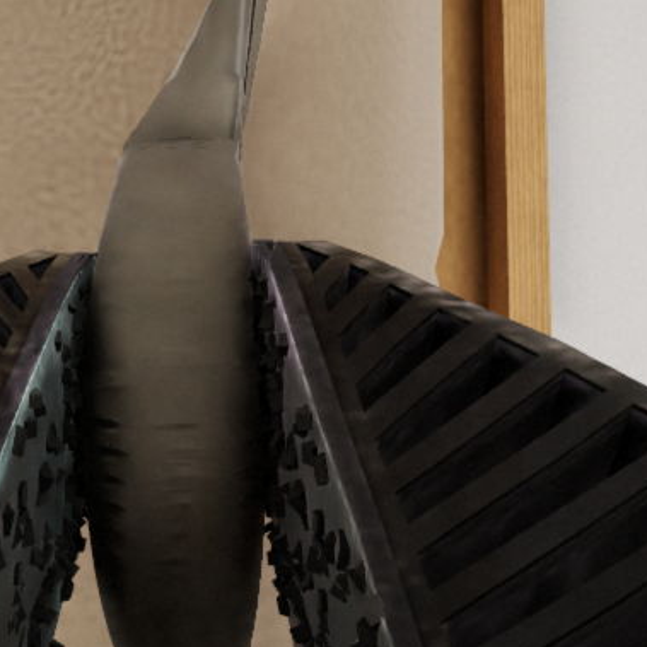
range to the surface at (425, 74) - 15.4 centimeters
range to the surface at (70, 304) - 6.7 centimeters
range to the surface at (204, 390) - 6.6 centimeters
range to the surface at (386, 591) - 4.7 centimeters
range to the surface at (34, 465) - 6.1 centimeters
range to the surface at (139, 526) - 6.6 centimeters
